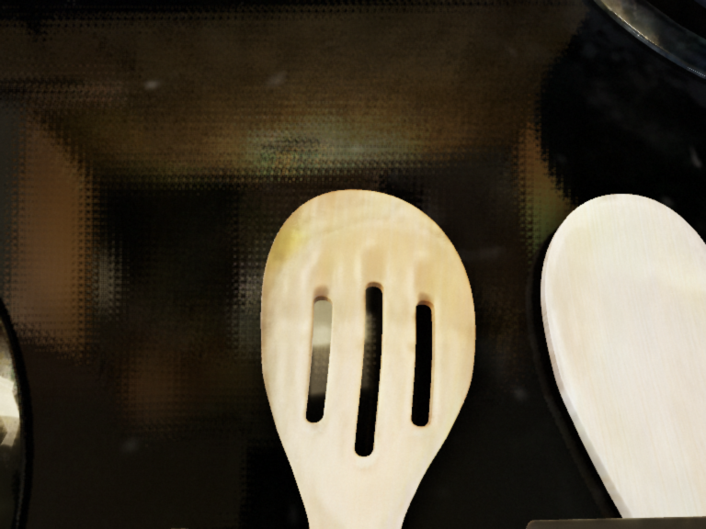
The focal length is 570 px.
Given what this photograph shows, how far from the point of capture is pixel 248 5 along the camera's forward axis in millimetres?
217

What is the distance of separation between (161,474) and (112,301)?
55mm

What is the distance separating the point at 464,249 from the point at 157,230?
0.10 meters

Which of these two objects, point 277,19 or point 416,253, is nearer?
point 416,253

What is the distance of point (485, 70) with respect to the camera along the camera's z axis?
0.696 ft

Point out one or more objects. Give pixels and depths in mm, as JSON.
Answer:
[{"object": "wooden spatula", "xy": [367, 242], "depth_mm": 167}]

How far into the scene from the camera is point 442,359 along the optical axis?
0.524 ft

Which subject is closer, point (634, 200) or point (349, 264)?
point (349, 264)

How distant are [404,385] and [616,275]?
3.07 inches

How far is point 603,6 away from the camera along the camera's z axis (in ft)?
0.72

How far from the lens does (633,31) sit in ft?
0.71

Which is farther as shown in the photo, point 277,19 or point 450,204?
point 277,19

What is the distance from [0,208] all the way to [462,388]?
0.16m

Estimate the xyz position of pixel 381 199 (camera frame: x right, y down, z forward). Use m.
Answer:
(0.008, -0.019, 0.169)

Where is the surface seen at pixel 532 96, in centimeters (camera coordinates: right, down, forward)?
(6.6, -6.1, 21.0)

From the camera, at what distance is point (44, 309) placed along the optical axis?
178mm

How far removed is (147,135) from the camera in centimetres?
19.8

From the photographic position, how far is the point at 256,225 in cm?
18.9
